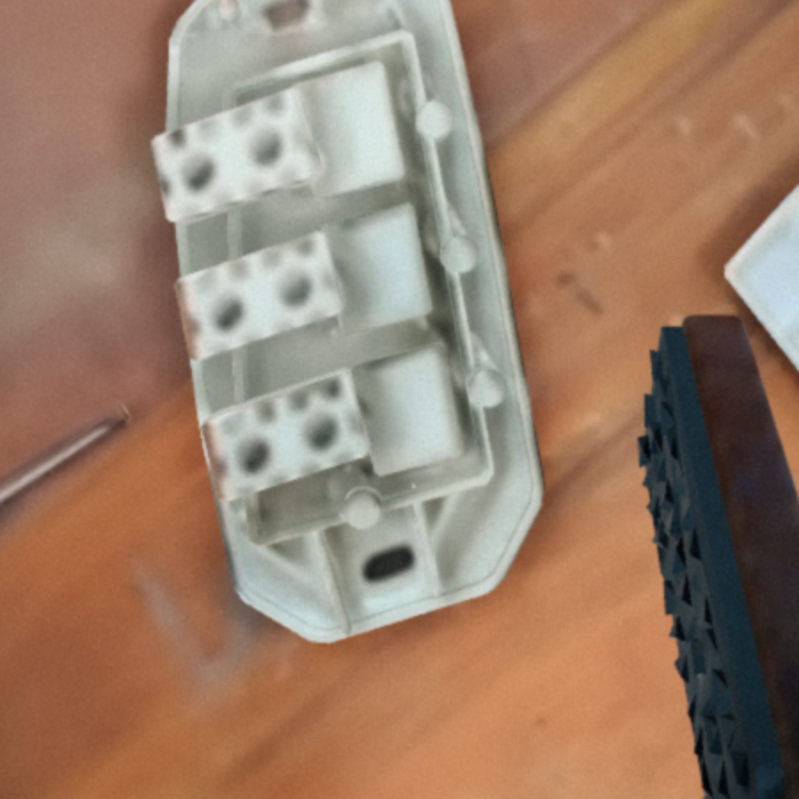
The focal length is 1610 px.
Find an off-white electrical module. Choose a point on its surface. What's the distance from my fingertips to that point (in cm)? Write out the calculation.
Where the fingertips would meet: at (299, 391), depth ≈ 16.4 cm
Off-white electrical module: at (327, 521), depth ≈ 23.7 cm
Ahead = object depth − fingertip depth = 23.7 − 16.4 = 7.3 cm
Right of the fingertips ≈ 0.0 cm
Down from the fingertips ≈ 2.4 cm
Distance = √(ahead² + right² + down²) = √(7.3² + 0.0² + 2.4²) = 7.7 cm
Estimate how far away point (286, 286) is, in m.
0.225
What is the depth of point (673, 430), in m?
0.150
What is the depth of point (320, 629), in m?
0.245
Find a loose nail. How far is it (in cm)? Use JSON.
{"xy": [70, 448], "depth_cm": 25.5}
